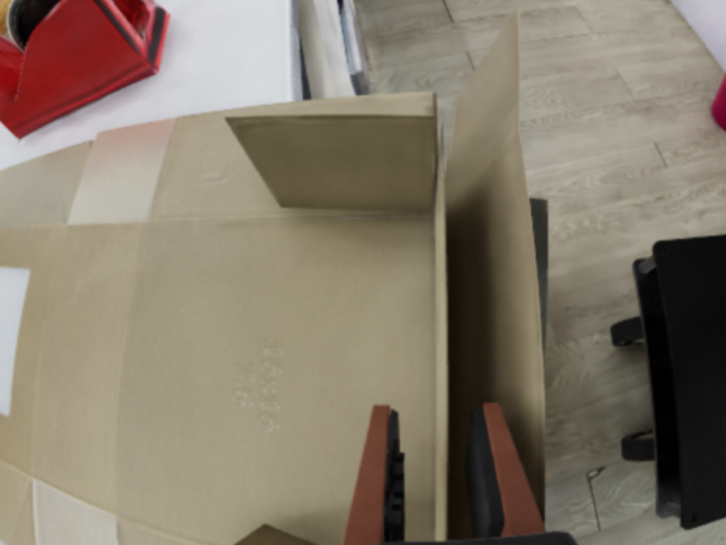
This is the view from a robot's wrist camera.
how far should the hand go to the side and up or down to be in front of the red tape dispenser
Give it in m.
left: 0.223 m and up: 0.146 m

How big is the gap between the gripper tips and the spot at [30, 260]? Give it in m.
about 0.283 m

Out of the spot at [16, 369] and the spot at [216, 294], which is closer to the end effector?
the spot at [216, 294]

Is the red tape dispenser still farther away than 0.2 m along the line the tool tip is pointing? (yes/no)
no

